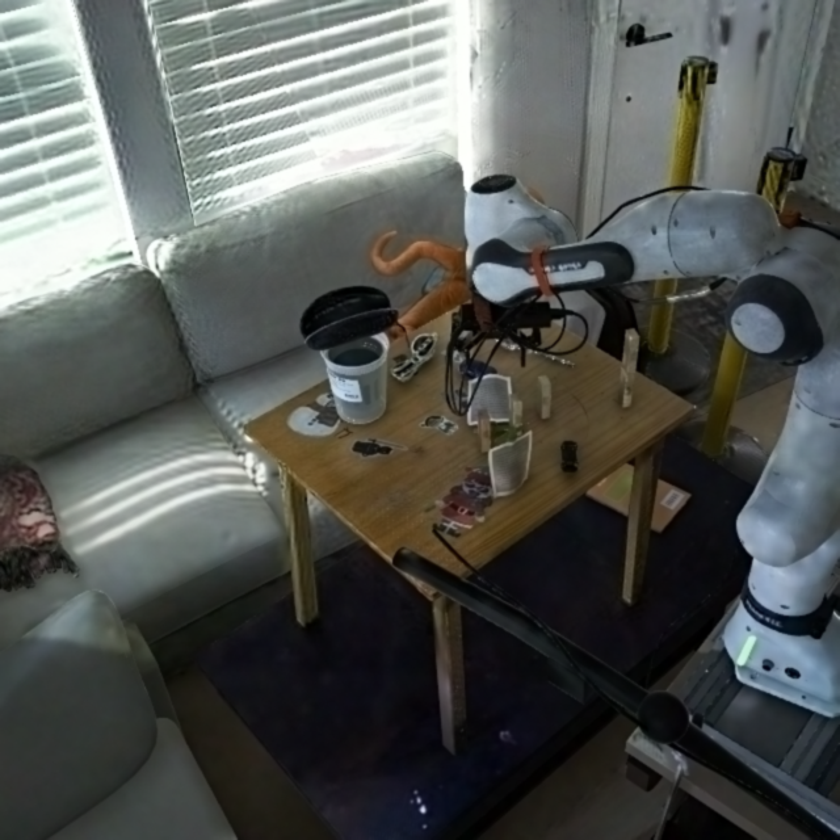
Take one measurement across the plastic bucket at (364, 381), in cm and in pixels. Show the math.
Physical size ≈ 9.6 cm
Edges: (332, 389), (386, 374)
Apparent size = √((386 - 332)² + (389 - 374)²) = 56 px
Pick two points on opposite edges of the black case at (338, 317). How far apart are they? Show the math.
Physical size ≈ 16.6 cm
Edges: (299, 319), (398, 316)
Apparent size = √((398 - 299)² + (319 - 316)²) = 99 px
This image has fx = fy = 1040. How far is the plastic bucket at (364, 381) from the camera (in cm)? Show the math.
Depth = focal length · physical size / apparent size = 1040 · 9.6 / 56 = 178.3 cm
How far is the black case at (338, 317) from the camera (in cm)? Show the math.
Depth = focal length · physical size / apparent size = 1040 · 16.6 / 99 = 174.4 cm
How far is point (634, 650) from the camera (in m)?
2.063
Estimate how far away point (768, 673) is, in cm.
161.3
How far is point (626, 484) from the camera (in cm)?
239.0
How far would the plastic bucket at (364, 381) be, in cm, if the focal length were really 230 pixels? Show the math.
Depth = focal length · physical size / apparent size = 230 · 9.6 / 56 = 39.4 cm
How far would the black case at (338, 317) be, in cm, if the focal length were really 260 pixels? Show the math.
Depth = focal length · physical size / apparent size = 260 · 16.6 / 99 = 43.6 cm
